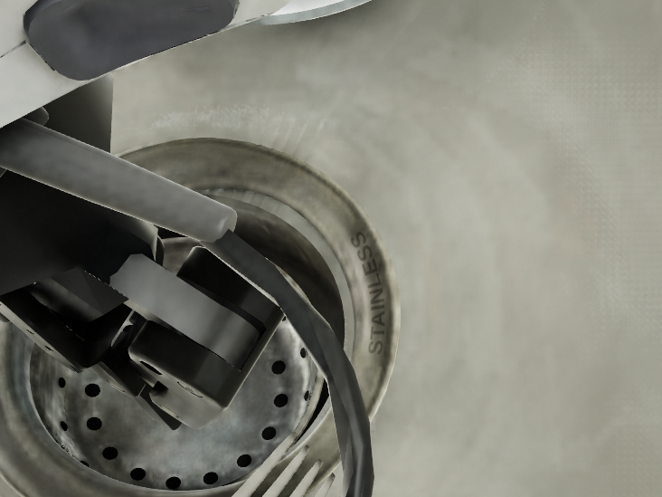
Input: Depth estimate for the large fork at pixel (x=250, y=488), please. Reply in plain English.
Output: It's roughly 43 cm from the lens.
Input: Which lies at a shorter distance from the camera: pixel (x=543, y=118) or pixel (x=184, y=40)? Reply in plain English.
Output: Pixel (x=184, y=40) is closer to the camera.
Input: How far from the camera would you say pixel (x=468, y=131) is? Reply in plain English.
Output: I'd estimate 48 cm.
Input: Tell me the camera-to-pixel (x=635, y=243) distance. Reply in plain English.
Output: 46 cm from the camera.
